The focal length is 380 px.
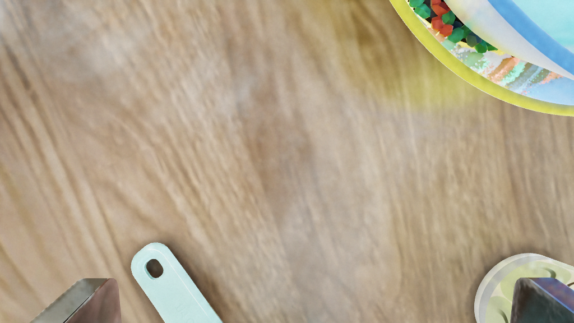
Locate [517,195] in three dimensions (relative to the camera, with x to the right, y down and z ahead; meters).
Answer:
(0.124, 0.019, 0.206)

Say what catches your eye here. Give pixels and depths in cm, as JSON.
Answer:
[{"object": "teal measuring scoop", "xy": [172, 305], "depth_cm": 18.1}]

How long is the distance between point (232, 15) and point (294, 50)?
3.2cm

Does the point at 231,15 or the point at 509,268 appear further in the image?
the point at 509,268

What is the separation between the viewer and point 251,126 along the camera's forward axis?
0.184 metres

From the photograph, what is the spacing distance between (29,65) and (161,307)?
0.411 feet

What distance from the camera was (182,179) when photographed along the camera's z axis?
185mm

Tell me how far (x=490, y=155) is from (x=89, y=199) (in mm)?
203

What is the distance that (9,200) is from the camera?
0.178 metres

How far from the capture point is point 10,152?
0.174 m

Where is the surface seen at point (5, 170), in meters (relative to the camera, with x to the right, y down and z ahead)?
(-0.130, 0.004, 0.175)

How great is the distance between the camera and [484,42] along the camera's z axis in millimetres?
163

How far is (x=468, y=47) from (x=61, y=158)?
0.192m

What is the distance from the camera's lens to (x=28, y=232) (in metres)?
0.181

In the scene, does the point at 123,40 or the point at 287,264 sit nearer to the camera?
the point at 123,40

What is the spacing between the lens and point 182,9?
0.566 ft

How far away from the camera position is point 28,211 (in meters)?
0.179
